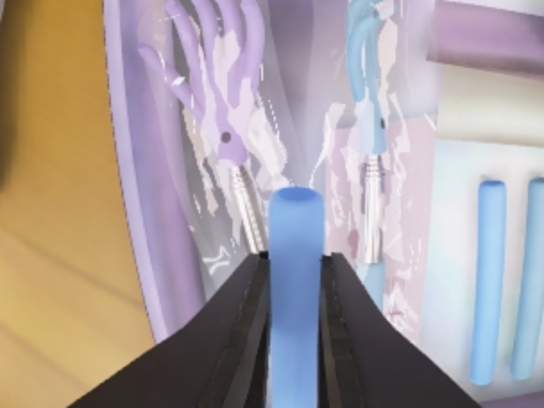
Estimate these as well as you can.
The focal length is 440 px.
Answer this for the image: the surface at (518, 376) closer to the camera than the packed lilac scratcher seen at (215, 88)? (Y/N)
N
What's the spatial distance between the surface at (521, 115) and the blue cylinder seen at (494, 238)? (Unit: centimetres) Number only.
5.5
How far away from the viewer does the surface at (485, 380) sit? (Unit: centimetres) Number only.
19.1
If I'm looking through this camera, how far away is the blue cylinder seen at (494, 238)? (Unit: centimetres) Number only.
17.1
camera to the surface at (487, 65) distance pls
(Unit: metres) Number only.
0.155
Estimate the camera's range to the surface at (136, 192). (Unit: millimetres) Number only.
150
